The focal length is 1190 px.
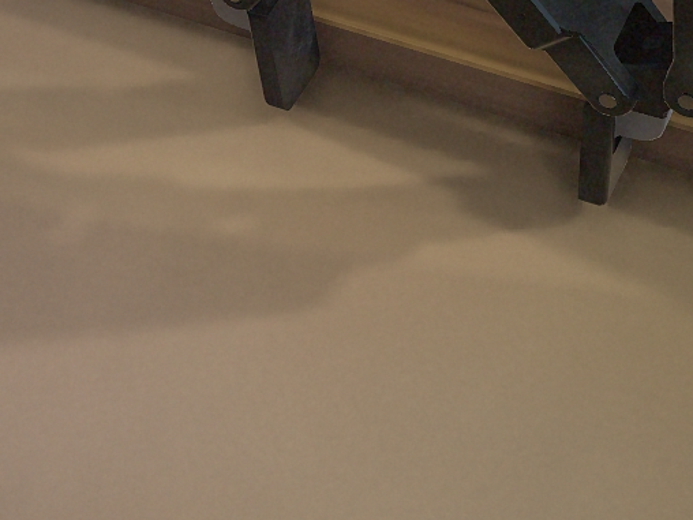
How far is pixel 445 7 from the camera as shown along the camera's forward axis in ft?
1.09

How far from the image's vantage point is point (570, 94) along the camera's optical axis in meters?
0.31

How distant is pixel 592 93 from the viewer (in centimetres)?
27.0

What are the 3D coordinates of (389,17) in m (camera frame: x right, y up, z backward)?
(0.012, 0.068, -0.333)

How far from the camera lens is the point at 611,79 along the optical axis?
0.26 metres

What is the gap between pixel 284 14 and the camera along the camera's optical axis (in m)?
0.32

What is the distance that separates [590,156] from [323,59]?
9.4cm

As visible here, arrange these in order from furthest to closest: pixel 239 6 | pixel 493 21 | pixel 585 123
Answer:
1. pixel 493 21
2. pixel 239 6
3. pixel 585 123

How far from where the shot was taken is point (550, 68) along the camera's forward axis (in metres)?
0.32

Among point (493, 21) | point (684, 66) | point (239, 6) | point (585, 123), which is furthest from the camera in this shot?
point (493, 21)

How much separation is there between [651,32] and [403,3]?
3.43 inches

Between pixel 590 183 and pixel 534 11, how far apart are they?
2.40 inches

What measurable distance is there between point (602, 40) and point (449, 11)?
7.8 centimetres

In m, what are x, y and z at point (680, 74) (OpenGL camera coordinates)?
(0.071, 0.040, -0.252)

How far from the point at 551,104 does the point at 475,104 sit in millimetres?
24

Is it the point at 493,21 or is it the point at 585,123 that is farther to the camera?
the point at 493,21

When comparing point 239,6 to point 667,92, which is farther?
point 239,6

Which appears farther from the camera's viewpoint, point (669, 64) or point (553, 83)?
point (553, 83)

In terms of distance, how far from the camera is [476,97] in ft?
1.08

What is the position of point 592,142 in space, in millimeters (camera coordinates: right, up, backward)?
(60, 28, -286)

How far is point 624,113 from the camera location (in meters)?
0.27

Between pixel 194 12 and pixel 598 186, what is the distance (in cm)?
13.7

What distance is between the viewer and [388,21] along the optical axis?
0.33m
